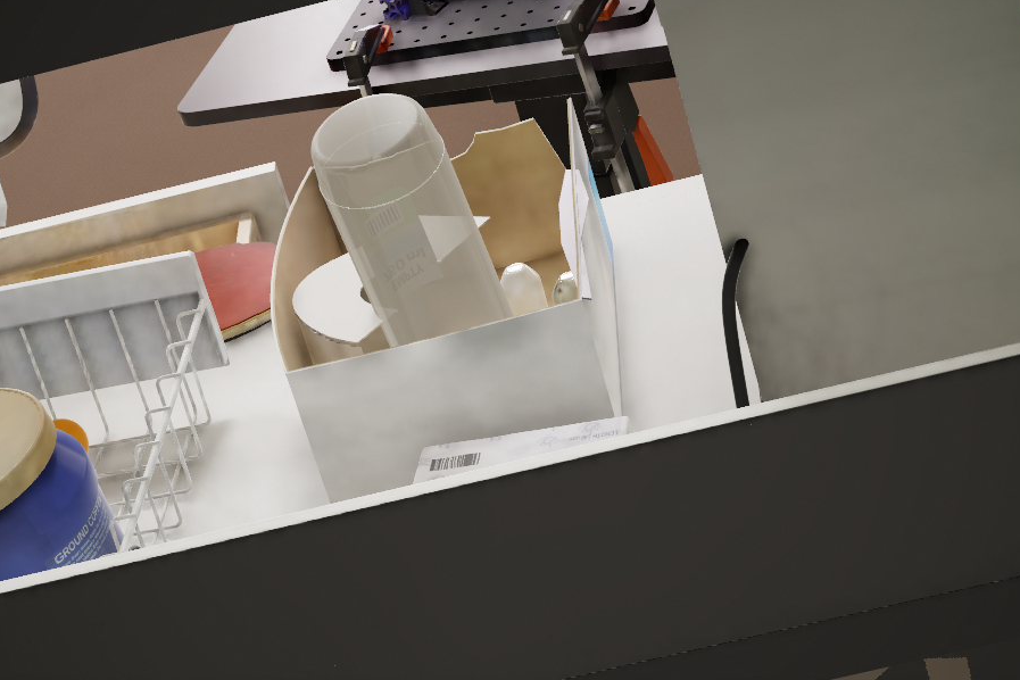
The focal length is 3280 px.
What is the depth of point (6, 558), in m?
2.102
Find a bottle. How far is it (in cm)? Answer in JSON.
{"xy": [426, 220], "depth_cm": 220.2}
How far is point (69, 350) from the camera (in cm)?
244.7
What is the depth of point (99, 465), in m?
2.428
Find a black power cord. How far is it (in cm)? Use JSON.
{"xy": [732, 271], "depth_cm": 205.7}
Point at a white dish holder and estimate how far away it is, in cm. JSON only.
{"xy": [152, 313], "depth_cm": 242.4}
